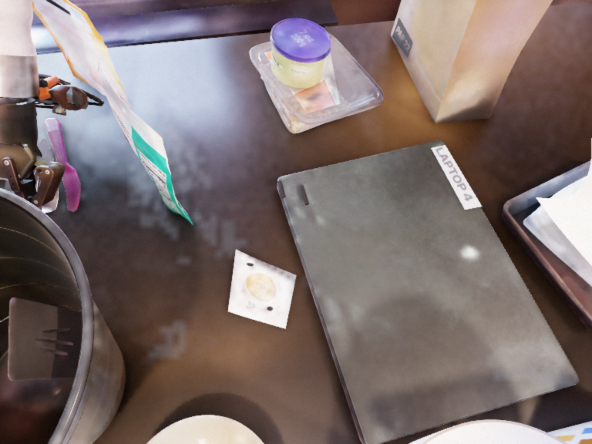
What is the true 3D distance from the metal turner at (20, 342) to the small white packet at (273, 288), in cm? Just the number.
33.6

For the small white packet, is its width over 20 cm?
no

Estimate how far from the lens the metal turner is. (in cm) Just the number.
27.2

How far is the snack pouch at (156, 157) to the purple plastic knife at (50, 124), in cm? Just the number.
31.7

